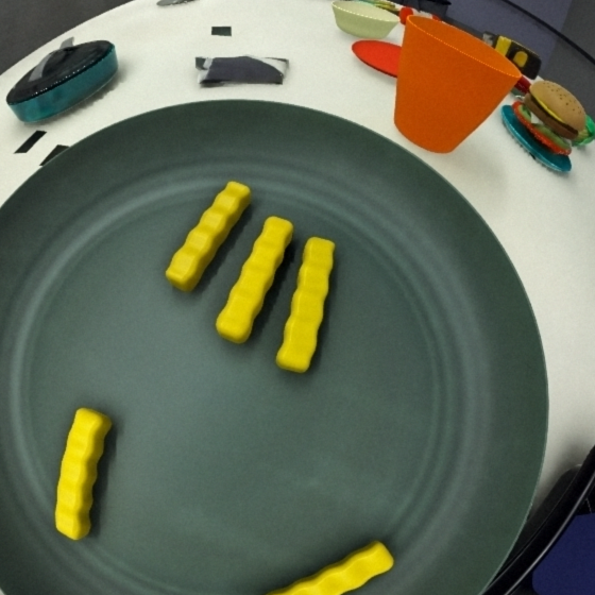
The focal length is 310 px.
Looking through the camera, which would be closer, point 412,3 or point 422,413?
point 422,413

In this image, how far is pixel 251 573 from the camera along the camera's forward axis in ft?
0.254

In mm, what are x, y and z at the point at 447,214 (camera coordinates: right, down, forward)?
(67, -37, 122)

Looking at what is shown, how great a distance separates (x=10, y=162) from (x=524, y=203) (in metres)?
0.399

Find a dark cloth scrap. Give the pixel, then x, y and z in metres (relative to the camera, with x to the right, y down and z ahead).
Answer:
[238, 66], at (-0.046, -0.189, 0.196)

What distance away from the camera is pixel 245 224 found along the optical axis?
131 mm

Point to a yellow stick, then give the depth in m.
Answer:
(336,573), 0.072 m

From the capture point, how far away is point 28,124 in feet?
0.535

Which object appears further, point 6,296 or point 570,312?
point 570,312

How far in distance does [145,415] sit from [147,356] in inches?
0.89

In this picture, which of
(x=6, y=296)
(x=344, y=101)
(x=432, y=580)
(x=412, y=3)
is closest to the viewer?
(x=432, y=580)

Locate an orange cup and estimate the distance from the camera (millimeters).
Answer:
[462, 79], 117 millimeters

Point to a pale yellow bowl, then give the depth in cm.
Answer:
(367, 20), 22.5 cm

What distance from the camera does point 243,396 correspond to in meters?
0.103

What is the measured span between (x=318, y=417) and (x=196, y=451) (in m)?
0.045

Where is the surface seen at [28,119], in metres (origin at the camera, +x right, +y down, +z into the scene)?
(-0.226, -0.149, 0.153)

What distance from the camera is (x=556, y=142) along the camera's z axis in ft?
0.639

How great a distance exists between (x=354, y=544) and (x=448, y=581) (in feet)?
0.133

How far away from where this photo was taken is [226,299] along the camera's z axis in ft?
0.382

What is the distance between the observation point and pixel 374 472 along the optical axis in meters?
0.097

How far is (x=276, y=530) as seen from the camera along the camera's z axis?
86 mm
